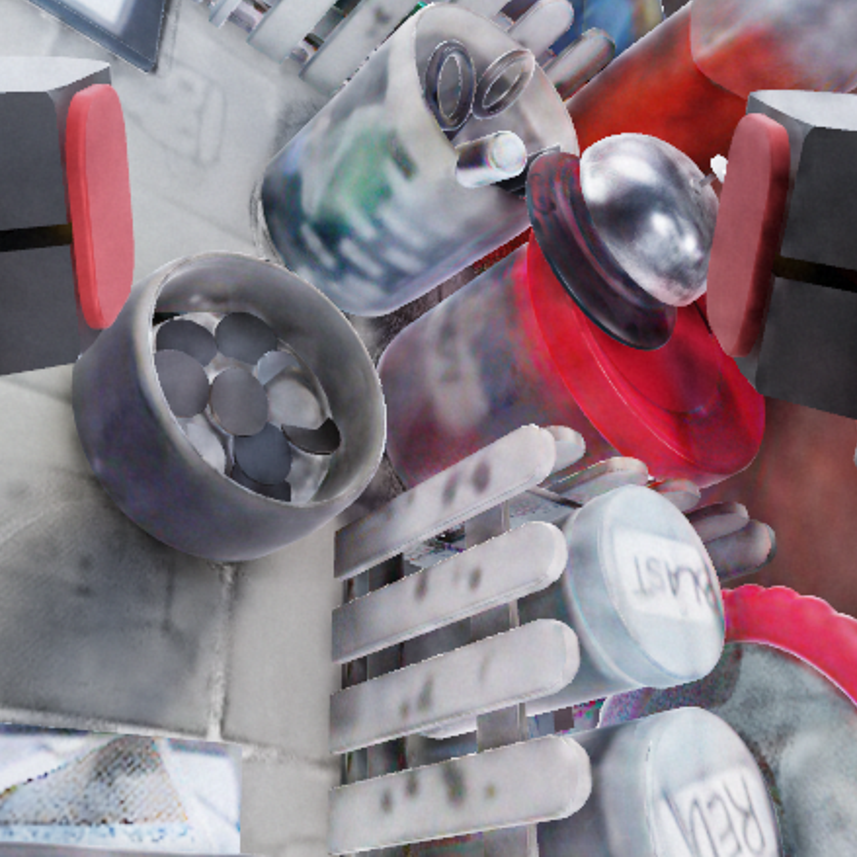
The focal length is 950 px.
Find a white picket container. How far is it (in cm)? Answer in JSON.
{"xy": [479, 561], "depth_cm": 28.3}
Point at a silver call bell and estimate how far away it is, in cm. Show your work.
Location: (631, 243)
Opposite edges: (600, 329), (632, 135)
Size in the image = sqrt((632 - 600)**2 + (329 - 135)**2) = 197 px
Actual size ~ 6.7 cm
Depth = focal length * actual size / size in the image = 950 * 6.7 / 197 = 32.3 cm
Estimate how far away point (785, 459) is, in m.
0.38
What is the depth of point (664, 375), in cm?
33.5
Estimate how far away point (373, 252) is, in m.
0.37
